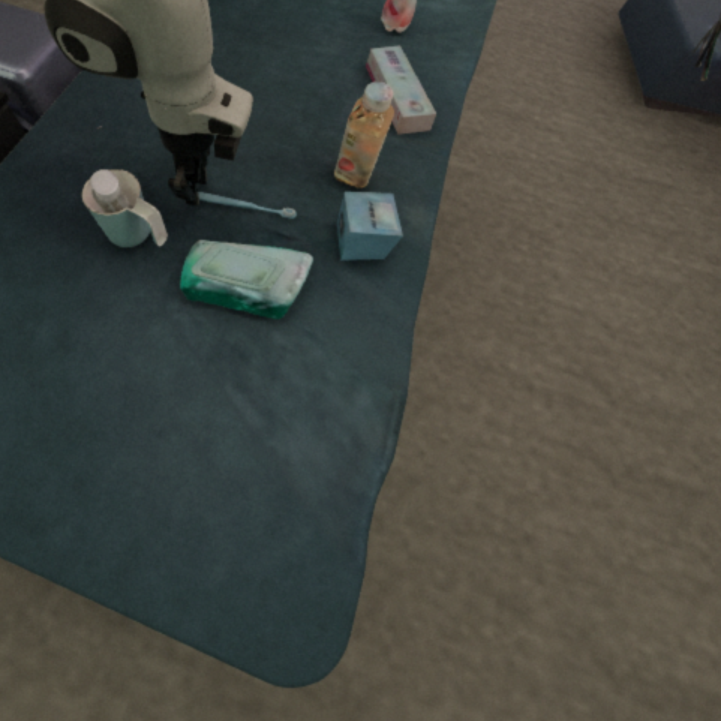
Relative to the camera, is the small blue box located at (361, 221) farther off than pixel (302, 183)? Nope.
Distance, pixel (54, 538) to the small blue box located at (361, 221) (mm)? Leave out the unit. 558
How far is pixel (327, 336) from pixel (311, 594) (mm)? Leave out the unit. 310
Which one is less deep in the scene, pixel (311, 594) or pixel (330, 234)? pixel (311, 594)
